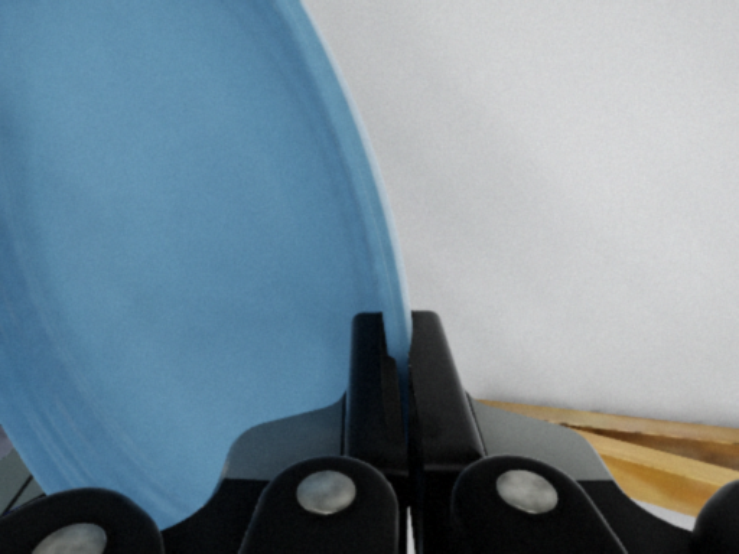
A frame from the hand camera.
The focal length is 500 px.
The surface at (x=257, y=168) lies at roughly 106 millimetres from the camera.
The surface at (x=313, y=234) lies at roughly 103 millimetres from the camera.
The surface at (x=673, y=463) lies at roughly 235 millimetres from the camera.
